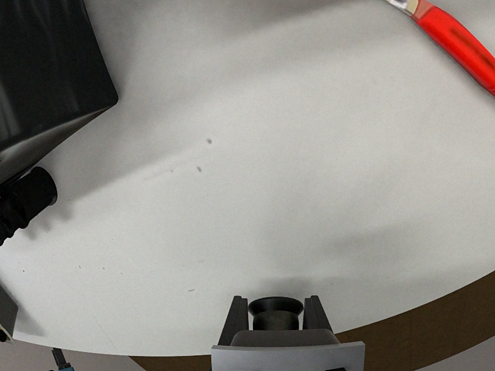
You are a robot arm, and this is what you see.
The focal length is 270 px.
Quick one: lateral offset from the jaws to the metal tray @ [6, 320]?
A: 356 mm right
B: 356 mm left
B
Robot self-check: advance 90 mm in gripper direction; still short of the metal tray?
A: No
B: Yes
A
For pointing straight at the metal tray, is the needed shift up or down in the camera frame?
A: up
B: down
B
